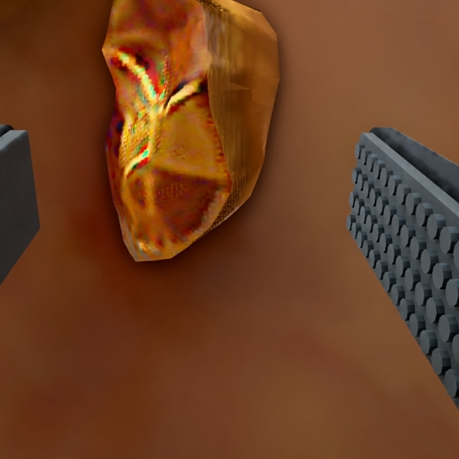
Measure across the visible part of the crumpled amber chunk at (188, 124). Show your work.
Physical size ≈ 5.9 cm
Opposite edges: (109, 127), (269, 122)
Size in pixels = √((269 − 109)² + (127 − 122)²) = 160 px
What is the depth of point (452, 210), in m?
0.07
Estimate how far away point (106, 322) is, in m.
0.21
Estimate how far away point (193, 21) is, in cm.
17.2
